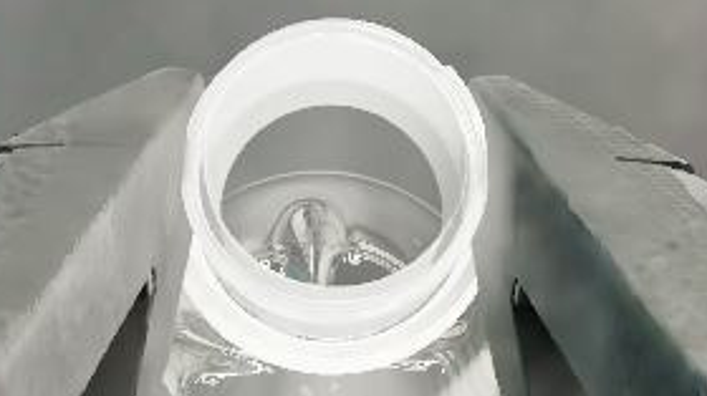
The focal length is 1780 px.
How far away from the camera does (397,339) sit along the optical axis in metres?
0.162

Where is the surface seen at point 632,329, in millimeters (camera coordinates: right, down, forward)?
(16, 8, 104)

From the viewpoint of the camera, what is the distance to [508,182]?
0.141 m

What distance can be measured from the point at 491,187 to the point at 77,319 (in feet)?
0.159

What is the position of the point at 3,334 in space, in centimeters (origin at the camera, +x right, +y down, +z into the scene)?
(-1.9, 0.7, 9.6)

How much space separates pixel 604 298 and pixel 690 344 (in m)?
0.016

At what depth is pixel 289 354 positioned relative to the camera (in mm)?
162

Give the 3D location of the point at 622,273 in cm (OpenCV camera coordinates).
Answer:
(1.6, 0.5, 10.7)

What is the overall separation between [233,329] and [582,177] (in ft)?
0.152

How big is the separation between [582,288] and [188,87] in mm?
50

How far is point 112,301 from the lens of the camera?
0.124 metres

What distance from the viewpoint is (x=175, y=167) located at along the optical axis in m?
0.148

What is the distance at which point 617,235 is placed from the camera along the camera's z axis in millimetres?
114

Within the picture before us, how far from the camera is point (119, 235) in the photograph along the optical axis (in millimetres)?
126

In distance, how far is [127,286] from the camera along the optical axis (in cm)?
13.0

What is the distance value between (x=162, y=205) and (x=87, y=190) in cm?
2.0

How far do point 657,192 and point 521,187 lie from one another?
0.015 m

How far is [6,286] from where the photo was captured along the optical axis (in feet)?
0.338
